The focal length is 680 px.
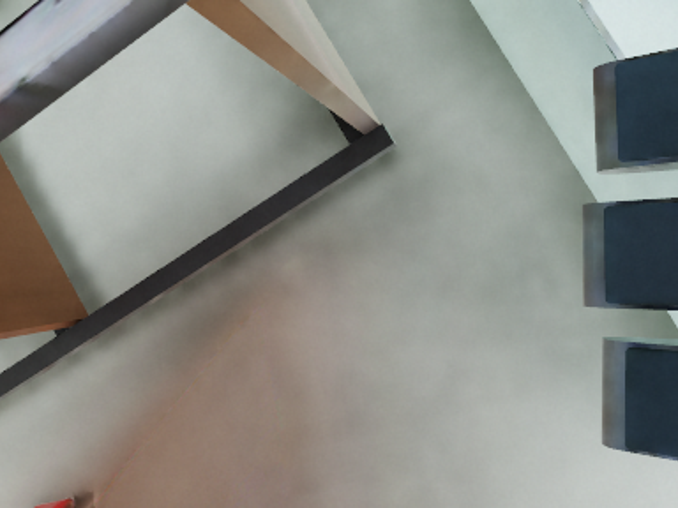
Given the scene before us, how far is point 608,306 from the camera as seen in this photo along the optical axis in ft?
0.499

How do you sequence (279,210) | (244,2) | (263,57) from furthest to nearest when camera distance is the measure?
(279,210) > (263,57) > (244,2)

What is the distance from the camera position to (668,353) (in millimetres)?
140

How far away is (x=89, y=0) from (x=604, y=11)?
20.3 centimetres

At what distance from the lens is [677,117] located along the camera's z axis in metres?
0.140

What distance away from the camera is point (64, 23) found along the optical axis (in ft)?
0.685

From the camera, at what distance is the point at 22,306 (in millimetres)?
567

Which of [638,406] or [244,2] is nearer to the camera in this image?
[638,406]

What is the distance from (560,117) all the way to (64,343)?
1.542 ft

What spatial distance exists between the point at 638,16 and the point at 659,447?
20.5cm

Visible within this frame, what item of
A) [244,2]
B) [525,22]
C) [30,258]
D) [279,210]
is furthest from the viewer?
[30,258]

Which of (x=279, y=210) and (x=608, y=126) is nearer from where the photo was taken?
(x=608, y=126)

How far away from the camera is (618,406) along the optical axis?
149 mm

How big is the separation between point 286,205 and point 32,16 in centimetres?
36.2

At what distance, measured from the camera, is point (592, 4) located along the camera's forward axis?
283mm

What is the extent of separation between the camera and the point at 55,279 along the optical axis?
0.625 meters

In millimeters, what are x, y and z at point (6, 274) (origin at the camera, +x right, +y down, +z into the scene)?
(-276, 17, 572)

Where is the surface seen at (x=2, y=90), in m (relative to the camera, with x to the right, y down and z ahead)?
(-0.105, -0.051, 0.215)

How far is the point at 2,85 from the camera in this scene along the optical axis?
0.704 feet

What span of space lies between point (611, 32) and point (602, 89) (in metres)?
0.150

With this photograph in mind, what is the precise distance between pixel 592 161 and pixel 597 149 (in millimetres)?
356

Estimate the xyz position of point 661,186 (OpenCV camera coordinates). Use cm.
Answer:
(16.6, -3.5, 34.3)

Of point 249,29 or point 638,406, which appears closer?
point 638,406
